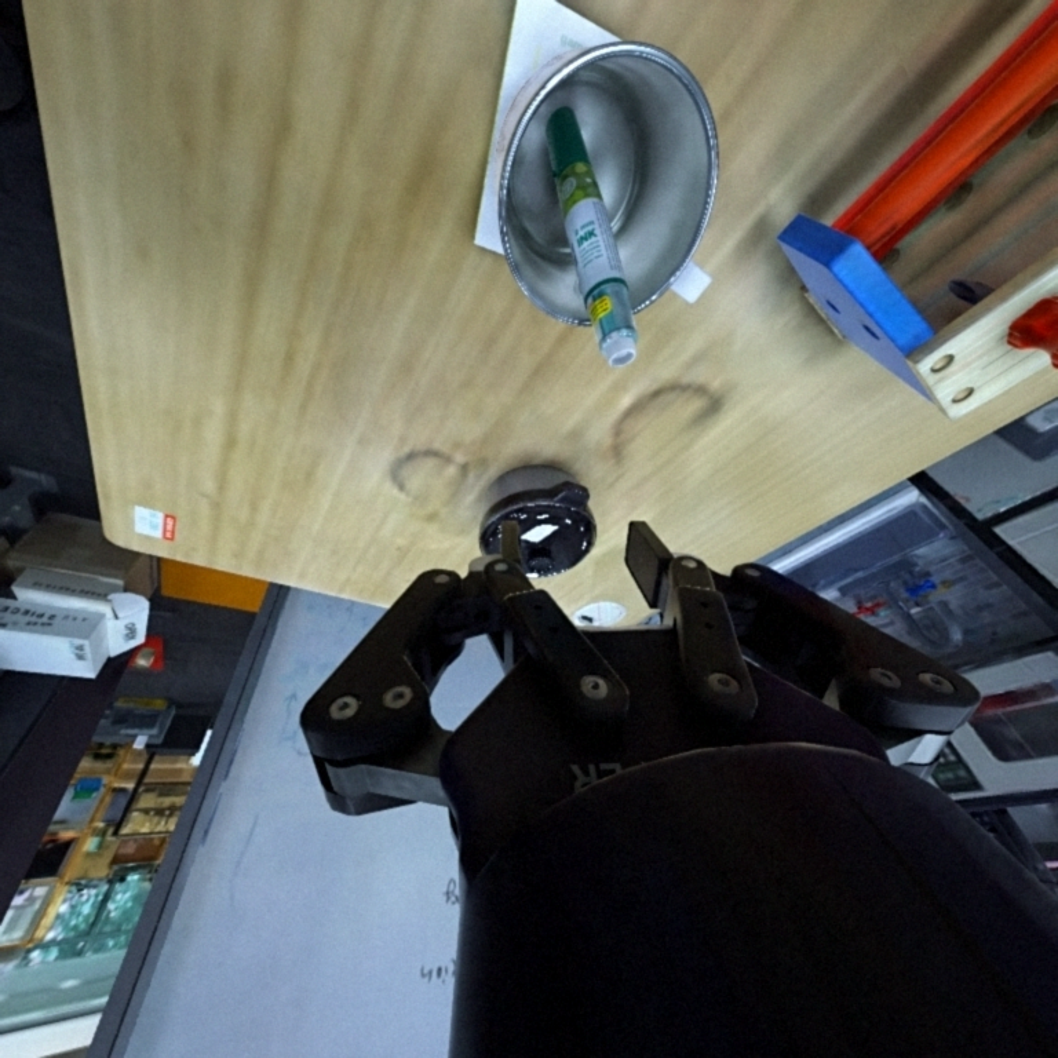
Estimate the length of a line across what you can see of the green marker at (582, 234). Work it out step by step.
Real span ≈ 2.1 cm
Endpoints: (567, 239), (611, 227)
Span in the image = √((611 - 567)² + (239 - 227)²) = 46 px
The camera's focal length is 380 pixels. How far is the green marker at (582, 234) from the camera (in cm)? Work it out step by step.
Distance from the camera = focal length · real span / span in the image = 380 · 2.1 / 46 = 17.3 cm
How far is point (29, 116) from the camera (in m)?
0.764
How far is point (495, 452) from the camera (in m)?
0.384
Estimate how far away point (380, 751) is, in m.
0.073
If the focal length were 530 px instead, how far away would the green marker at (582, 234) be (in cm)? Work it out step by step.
Distance from the camera = focal length · real span / span in the image = 530 · 2.1 / 46 = 24.2 cm
